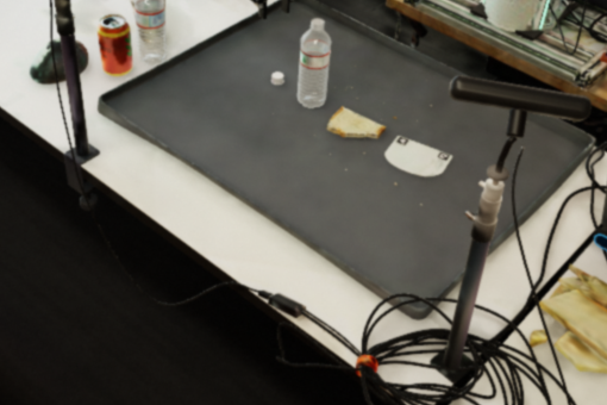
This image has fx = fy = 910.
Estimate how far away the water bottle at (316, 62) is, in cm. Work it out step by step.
True span ≈ 5.9 cm
Endpoints: (300, 61), (329, 64)
Span in the image = √((329 − 300)² + (64 − 61)²) = 29 px
Distance = focal length × true span ÷ span in the image = 910 × 5.9 ÷ 29 = 185.1 cm
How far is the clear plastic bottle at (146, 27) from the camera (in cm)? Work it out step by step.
True span ≈ 6.2 cm
Endpoints: (135, 28), (165, 26)
Span in the image = √((165 − 135)² + (28 − 26)²) = 30 px
Distance = focal length × true span ÷ span in the image = 910 × 6.2 ÷ 30 = 188.1 cm
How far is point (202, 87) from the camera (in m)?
1.919
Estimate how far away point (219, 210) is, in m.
1.644
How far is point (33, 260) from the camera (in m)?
2.520
